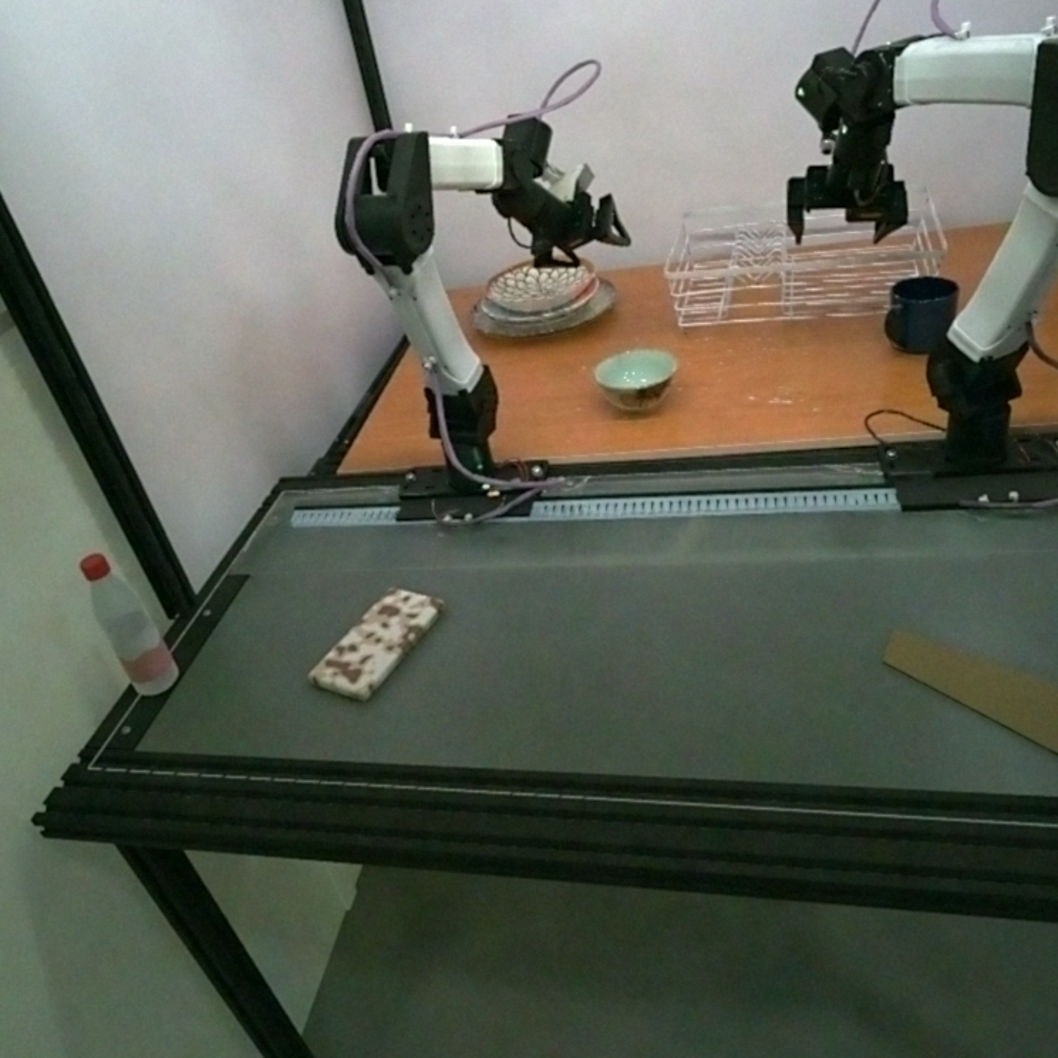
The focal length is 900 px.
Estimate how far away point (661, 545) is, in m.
1.042
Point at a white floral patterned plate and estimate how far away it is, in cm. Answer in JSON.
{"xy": [560, 283], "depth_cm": 166.8}
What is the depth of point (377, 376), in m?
1.664
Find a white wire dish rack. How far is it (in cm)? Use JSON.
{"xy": [808, 265], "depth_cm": 133.0}
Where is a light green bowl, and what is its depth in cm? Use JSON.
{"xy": [652, 371], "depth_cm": 132.2}
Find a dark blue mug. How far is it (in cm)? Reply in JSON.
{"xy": [930, 306], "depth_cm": 122.6}
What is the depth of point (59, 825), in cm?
86.5
